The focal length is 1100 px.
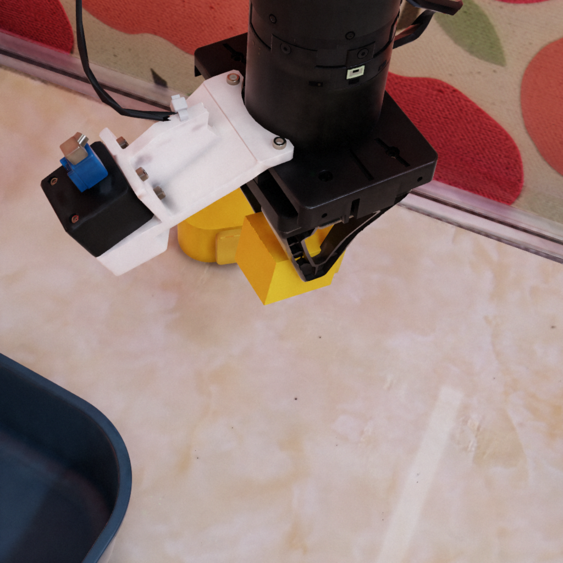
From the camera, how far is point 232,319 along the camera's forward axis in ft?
2.086

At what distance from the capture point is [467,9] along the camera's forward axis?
643 mm

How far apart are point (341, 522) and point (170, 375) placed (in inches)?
4.92

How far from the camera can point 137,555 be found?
55.1 centimetres

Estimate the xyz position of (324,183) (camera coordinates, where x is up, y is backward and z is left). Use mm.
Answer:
(38, -436, -17)

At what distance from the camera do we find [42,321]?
0.627 meters

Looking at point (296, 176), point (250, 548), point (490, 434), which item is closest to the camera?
point (296, 176)

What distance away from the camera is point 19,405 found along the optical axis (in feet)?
1.814

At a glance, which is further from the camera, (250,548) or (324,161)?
(250,548)

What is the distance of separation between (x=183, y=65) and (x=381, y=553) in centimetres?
38.5

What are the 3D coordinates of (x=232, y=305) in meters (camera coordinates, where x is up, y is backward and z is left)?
(-0.014, -0.641, 0.029)

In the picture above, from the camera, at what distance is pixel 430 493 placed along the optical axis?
58.0 centimetres

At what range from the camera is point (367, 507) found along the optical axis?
57.3 cm

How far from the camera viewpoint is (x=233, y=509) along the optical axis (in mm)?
568

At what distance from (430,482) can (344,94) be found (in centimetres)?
24.7

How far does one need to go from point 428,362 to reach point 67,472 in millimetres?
209

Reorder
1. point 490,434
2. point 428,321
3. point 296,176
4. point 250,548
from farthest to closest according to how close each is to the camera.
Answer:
point 428,321, point 490,434, point 250,548, point 296,176

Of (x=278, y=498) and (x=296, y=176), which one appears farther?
(x=278, y=498)

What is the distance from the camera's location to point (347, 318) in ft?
2.103

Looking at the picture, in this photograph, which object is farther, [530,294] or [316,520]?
[530,294]

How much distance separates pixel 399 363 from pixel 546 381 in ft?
0.273

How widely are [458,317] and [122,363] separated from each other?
196 millimetres

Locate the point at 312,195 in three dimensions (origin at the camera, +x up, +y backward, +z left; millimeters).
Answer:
(34, -432, -12)
